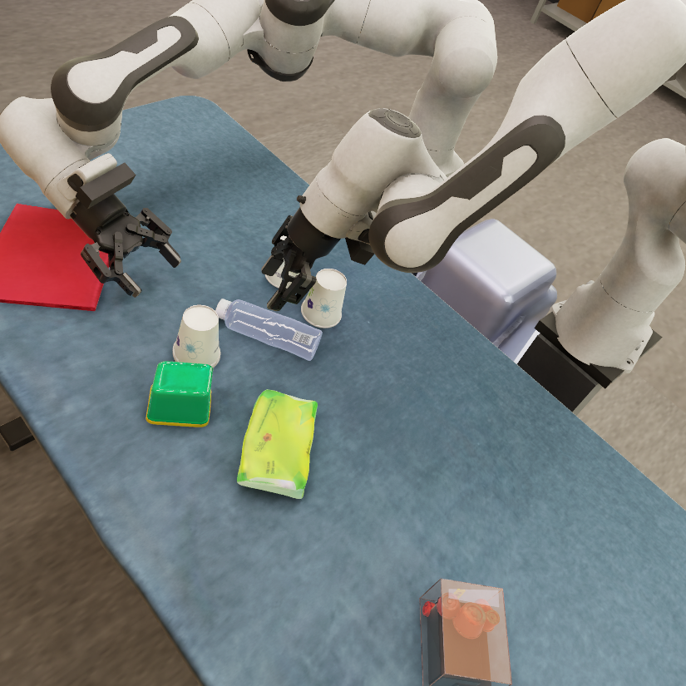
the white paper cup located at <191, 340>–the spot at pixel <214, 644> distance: 422 mm
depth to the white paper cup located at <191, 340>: 999 mm
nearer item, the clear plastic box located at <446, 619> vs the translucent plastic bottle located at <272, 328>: The clear plastic box
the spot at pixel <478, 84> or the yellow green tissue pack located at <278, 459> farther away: The spot at pixel <478, 84>
